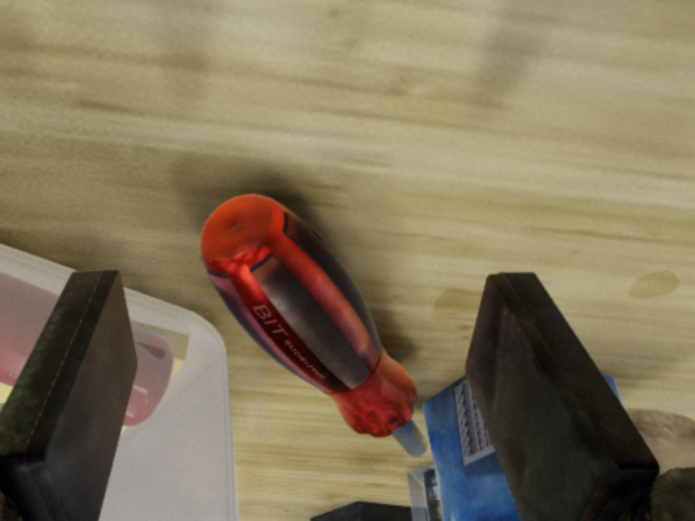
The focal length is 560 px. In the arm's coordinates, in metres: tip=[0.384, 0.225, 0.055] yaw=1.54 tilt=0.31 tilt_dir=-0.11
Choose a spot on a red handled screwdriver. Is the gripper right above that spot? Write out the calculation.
Red handled screwdriver: at (342, 358)
Going straight down, the gripper lands at: (300, 122)
Gap right in the image ≈ 0.014 m
Gap up in the image ≈ -0.055 m
Image right, in the arm's axes = (cos(yaw), sin(yaw)) = (cos(1.54), sin(1.54)) = (0.031, 1.000)
Image up, in the arm's axes = (-sin(yaw), cos(yaw)) = (-1.000, 0.031)
Move = gap right × image right + gap up × image up = 0.014 × (0.031, 1.000) + (-0.055) × (-1.000, 0.031) = (0.055, 0.012) m
New position = tip + move = (0.384, 0.225) + (0.055, 0.012) = (0.439, 0.237) m
Length of the move = √(0.055² + 0.012²) = 0.056 m
Lined up (within 0.02 m)? 0.056 ≥ 0.02, so no
